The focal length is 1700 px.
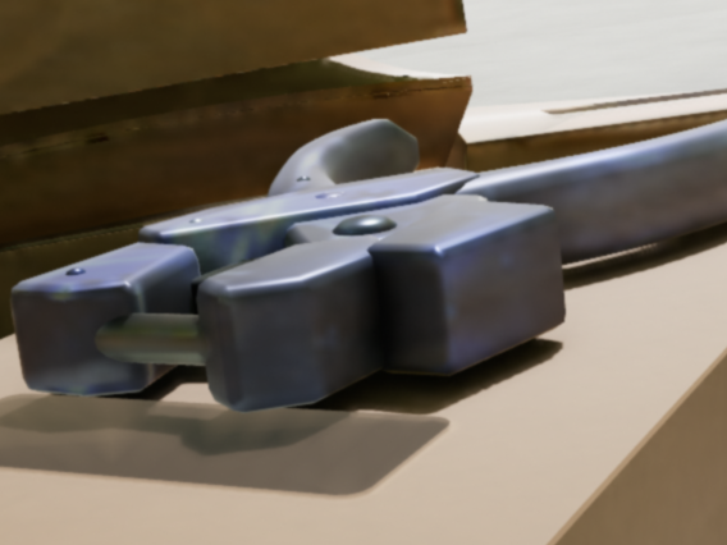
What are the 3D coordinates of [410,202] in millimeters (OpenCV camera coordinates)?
(8, -12, 288)

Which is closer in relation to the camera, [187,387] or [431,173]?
[187,387]

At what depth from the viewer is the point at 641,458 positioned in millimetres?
218

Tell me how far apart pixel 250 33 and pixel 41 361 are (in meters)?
0.178

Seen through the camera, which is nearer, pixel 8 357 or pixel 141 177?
pixel 8 357

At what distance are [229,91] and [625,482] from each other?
0.962 feet

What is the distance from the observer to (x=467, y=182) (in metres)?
0.299

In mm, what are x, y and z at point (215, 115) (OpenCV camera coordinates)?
(-37, -39, 430)

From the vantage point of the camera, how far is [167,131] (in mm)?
428

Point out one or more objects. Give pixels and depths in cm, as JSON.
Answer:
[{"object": "silver hand hole puncher", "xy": [440, 296], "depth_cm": 24.5}]

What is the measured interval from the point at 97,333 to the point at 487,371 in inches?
2.29

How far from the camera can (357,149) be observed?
384 millimetres

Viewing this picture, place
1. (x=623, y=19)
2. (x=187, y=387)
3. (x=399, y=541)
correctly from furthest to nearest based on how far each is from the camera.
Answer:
(x=623, y=19)
(x=187, y=387)
(x=399, y=541)

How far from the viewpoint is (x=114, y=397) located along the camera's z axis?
26.1 centimetres

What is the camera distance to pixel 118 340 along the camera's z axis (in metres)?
0.250

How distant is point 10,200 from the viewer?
1.419 feet

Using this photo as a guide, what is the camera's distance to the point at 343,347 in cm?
24.3

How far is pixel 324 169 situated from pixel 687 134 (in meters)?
0.072
